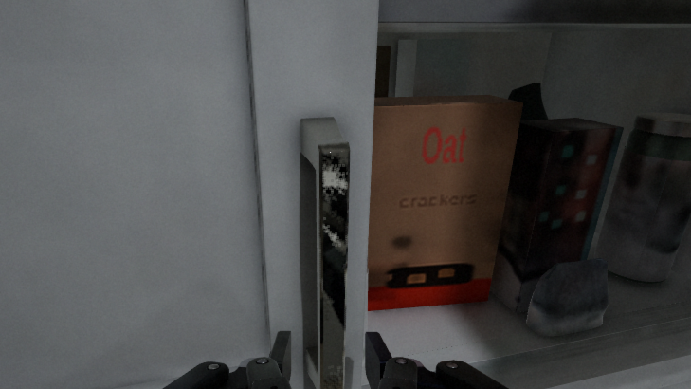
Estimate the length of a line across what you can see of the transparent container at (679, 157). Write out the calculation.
Actual span: about 16.5 cm
Edge pixels: (625, 279), (681, 113)
Span in pixels = sqrt((681 - 625)^2 + (279 - 113)^2) = 175 px
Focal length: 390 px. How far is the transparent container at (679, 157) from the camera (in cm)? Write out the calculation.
Distance = focal length * actual span / span in pixels = 390 * 16.5 / 175 = 36.8 cm
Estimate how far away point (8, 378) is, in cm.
19.9
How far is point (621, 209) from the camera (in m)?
0.39
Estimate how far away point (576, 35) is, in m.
0.50
